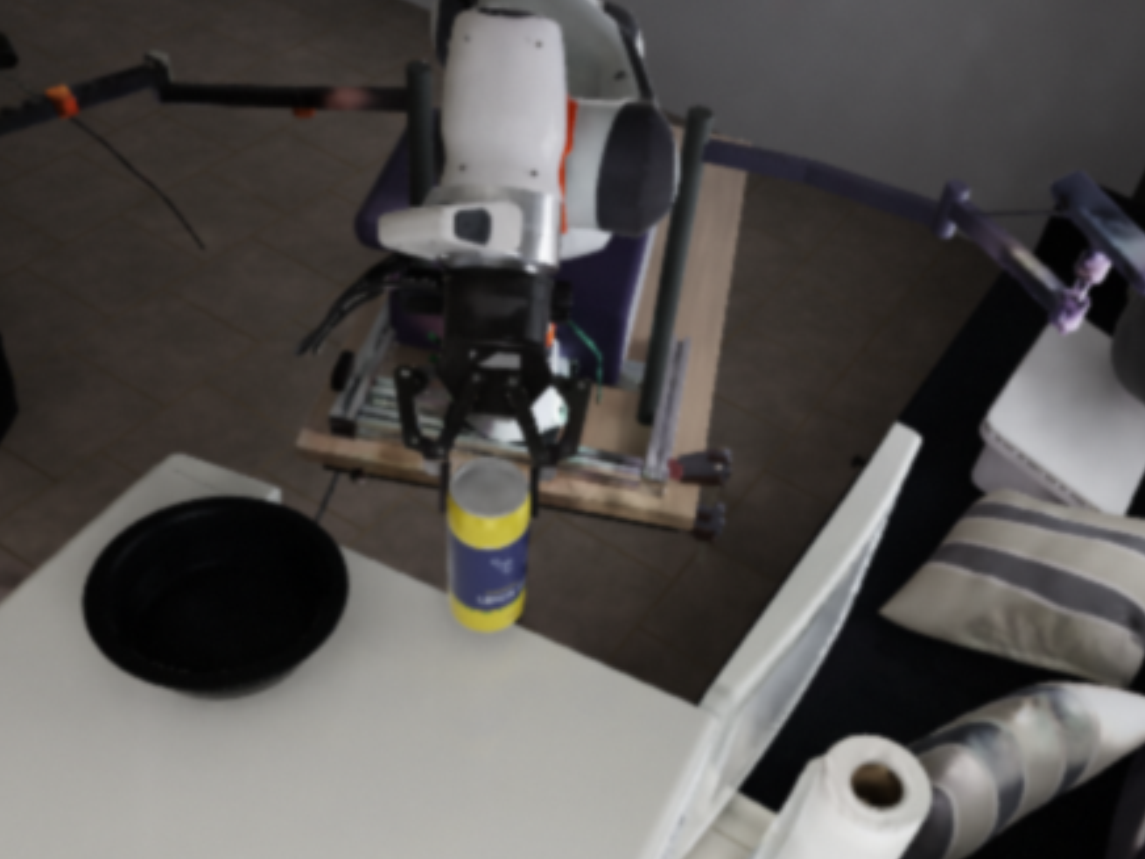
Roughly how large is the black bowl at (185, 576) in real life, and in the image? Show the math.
Real size ≈ 18.0 cm
Opposite edges: (81, 598), (346, 598)
Apparent size = 346 - 81 = 265 px
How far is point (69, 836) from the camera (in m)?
0.768
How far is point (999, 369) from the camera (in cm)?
260.1
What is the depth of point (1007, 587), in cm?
193.7
